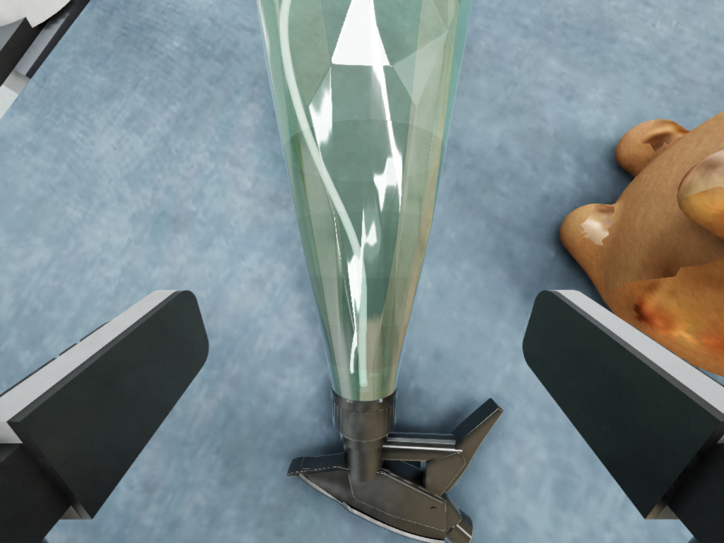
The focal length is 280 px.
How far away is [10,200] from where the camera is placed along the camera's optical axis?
170 millimetres

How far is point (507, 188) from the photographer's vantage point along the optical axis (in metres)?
0.168

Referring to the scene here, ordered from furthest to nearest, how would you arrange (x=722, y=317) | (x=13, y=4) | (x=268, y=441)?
1. (x=13, y=4)
2. (x=268, y=441)
3. (x=722, y=317)

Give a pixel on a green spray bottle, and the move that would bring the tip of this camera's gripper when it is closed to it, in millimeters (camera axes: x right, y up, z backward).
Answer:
(335, 64), offset (-10, 79, -15)

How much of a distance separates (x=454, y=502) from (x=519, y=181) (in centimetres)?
17.9

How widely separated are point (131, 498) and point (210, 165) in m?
0.191

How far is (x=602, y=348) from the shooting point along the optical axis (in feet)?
0.165

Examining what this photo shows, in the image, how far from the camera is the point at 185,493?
0.483 feet

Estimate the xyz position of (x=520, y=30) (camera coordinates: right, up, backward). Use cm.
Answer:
(10.5, 15.9, -18.2)

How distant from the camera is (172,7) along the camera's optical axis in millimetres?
187

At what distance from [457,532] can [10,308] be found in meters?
0.272

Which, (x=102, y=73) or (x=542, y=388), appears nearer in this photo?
(x=542, y=388)

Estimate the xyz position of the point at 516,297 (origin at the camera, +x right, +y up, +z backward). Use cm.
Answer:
(8.9, -1.5, -15.9)

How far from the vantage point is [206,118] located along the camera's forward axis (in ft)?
0.578

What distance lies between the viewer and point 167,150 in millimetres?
173

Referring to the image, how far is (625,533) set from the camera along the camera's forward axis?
0.468 ft

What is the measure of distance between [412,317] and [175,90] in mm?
208

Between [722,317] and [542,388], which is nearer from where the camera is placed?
[722,317]
